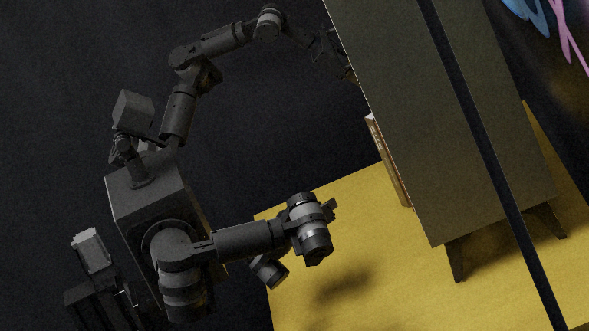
Determine whether pixel <148, 171> is located at a distance greater than 850 cm from the camera.
Nope

depth check: pixel <439, 35> vs pixel <286, 123>, which is farther
Pixel <286, 123>

Estimate, in the real 3D scene, the distance from pixel <148, 171> to pixel <395, 250>.
67 cm

From where this photo was taken, how far away is pixel <395, 250>?
446 cm

please estimate depth for pixel <89, 250>
417 cm

how far away is pixel <483, 282> from the camera in this shot
415 cm

Please determine how far apart pixel <89, 250> and pixel <286, 123> are.
145 cm

What depth does the camera see pixel <416, 57> at?
395 cm

